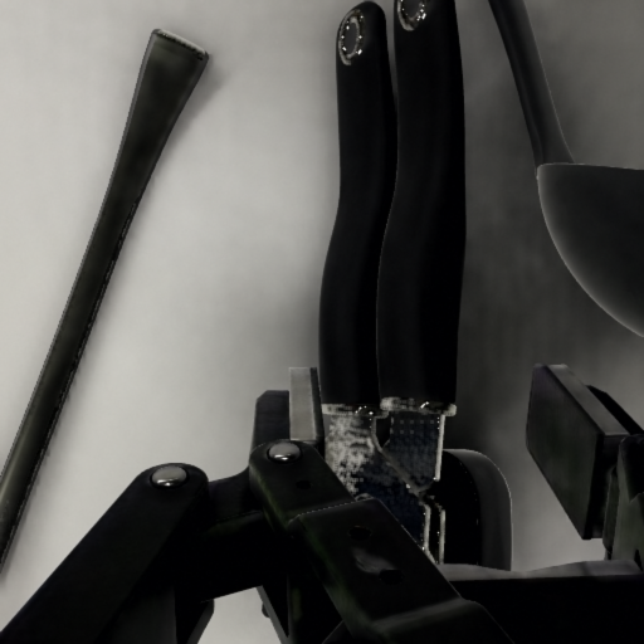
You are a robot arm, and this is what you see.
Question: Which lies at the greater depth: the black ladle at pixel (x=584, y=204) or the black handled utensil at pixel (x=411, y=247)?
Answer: The farther one is the black handled utensil.

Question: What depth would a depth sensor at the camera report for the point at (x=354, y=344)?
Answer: 0.206 m or so.

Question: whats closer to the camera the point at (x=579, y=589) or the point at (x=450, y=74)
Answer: The point at (x=579, y=589) is the nearer one.

